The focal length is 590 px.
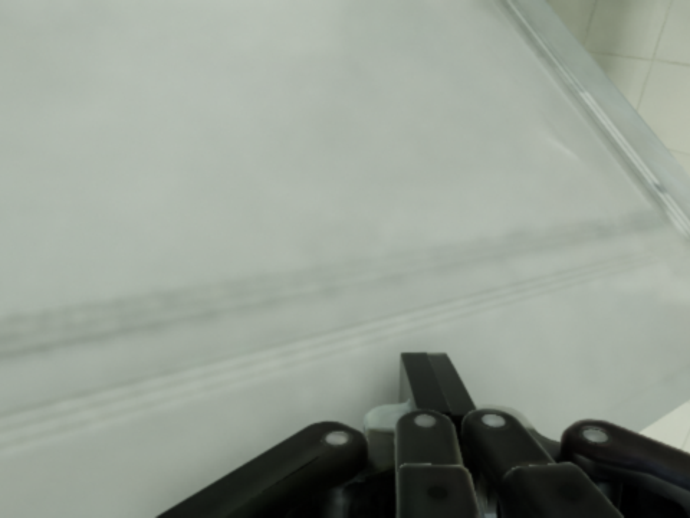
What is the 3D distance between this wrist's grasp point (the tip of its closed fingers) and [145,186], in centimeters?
9.7

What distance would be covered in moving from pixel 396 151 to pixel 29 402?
0.158m

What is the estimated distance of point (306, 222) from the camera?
19.2 cm

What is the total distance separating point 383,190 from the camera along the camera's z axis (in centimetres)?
21.9

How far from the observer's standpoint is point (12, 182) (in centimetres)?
15.2

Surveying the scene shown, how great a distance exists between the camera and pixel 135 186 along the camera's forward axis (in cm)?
16.9

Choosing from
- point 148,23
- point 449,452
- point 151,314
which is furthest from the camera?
point 148,23

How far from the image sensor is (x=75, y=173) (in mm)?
162

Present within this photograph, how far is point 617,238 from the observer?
29.1cm

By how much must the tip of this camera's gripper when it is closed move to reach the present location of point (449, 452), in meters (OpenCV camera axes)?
(-0.003, 0.000, -0.058)

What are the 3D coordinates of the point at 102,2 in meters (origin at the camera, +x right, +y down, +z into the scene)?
(-0.084, -0.089, 0.206)

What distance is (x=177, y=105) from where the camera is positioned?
0.195 meters

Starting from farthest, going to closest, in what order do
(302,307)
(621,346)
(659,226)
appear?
1. (659,226)
2. (621,346)
3. (302,307)

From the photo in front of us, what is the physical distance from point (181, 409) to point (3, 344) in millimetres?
41

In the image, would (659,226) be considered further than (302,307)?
Yes

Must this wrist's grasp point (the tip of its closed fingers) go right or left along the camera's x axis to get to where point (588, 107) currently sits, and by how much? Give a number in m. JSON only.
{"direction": "right", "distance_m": 0.130}

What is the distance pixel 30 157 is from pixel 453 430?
12.8cm

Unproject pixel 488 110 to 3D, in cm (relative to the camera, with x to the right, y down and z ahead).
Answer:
(7.2, -7.4, 29.5)

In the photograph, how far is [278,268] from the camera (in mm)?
176

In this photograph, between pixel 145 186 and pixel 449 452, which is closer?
pixel 449 452

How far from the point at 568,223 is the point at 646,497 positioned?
0.175m

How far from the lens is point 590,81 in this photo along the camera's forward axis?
385 millimetres

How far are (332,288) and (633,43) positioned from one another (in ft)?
2.760

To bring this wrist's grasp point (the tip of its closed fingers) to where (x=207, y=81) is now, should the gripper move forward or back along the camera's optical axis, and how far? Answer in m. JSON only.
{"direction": "forward", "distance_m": 0.044}

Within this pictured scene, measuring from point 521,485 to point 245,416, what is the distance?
2.92 inches

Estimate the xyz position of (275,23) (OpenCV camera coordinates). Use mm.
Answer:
(-29, -99, 249)

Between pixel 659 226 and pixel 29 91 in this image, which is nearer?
pixel 29 91
